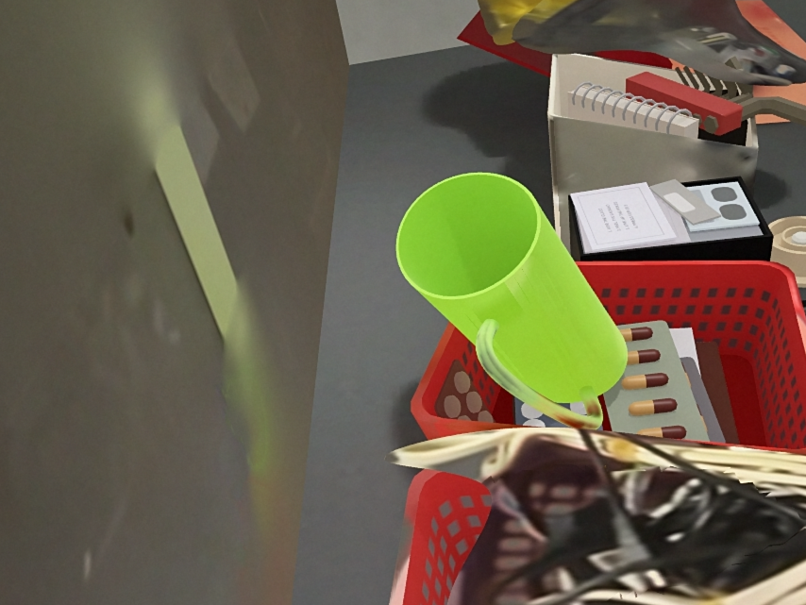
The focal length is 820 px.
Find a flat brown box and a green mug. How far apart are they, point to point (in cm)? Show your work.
Flat brown box: pixel (718, 395), depth ≈ 37.1 cm
Green mug: pixel (508, 285), depth ≈ 29.0 cm
Offset across the image ≈ 10.6 cm
Depth offset = 37.1 − 29.0 = 8.1 cm
Distance = √(offset across the image² + depth offset²) = √(10.6² + 8.1²) = 13.3 cm
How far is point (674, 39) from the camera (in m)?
0.491
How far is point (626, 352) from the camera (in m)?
0.368
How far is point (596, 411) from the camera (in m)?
0.330
